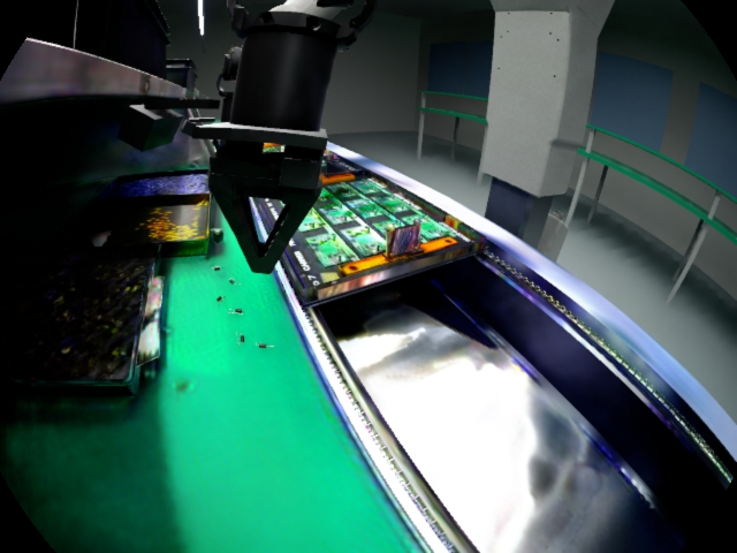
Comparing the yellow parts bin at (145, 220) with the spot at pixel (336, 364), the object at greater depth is the yellow parts bin at (145, 220).
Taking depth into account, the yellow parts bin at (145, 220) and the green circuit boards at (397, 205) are 36.4 centimetres apart.
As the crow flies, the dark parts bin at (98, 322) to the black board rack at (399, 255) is 28.3 centimetres.
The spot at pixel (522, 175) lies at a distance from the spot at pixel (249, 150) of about 54.1 centimetres.
